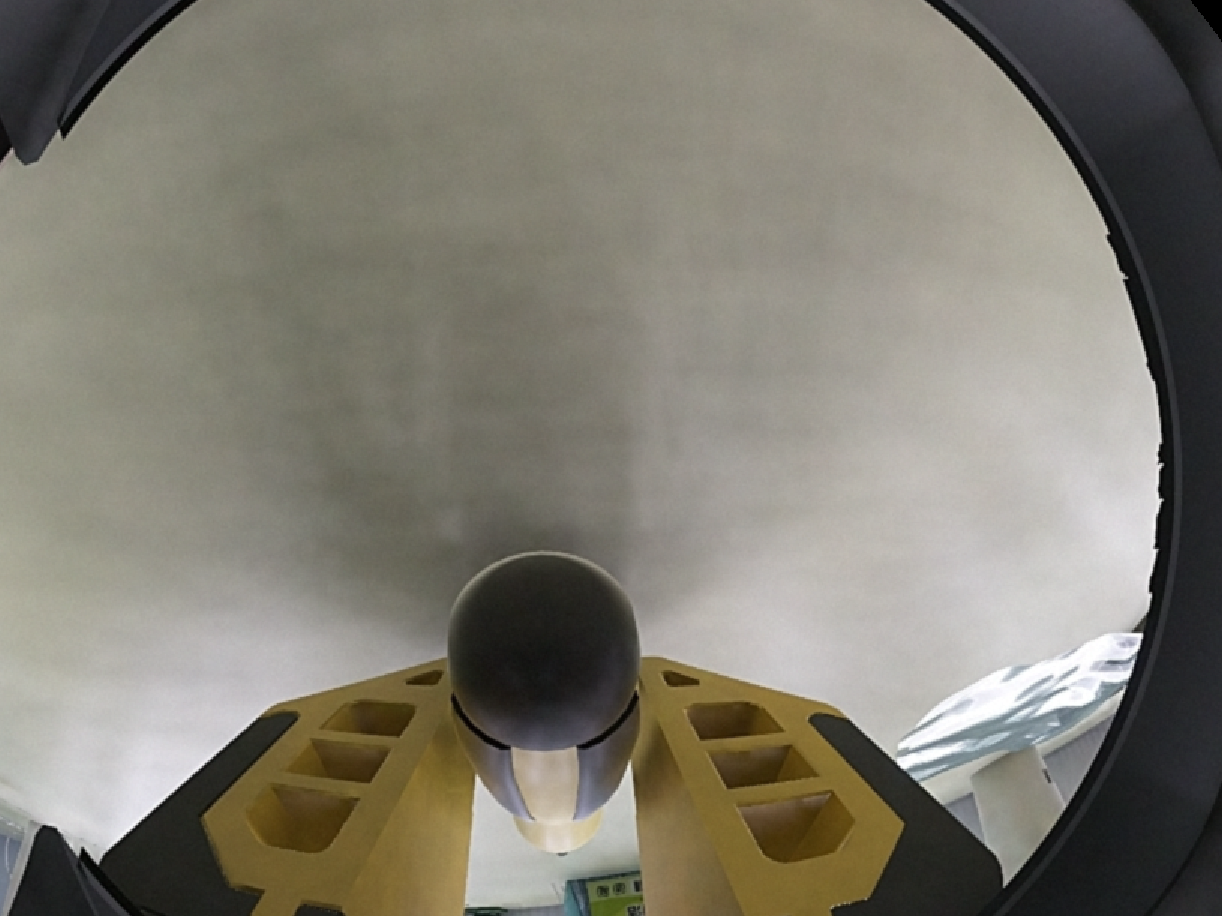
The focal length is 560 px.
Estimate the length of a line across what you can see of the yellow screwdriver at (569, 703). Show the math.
Actual size ≈ 2.3 cm
Edges: (451, 703), (638, 703)
Apparent size = 638 - 451 = 187 px
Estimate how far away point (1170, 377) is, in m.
0.008
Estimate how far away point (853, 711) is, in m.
0.148
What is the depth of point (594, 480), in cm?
7.4
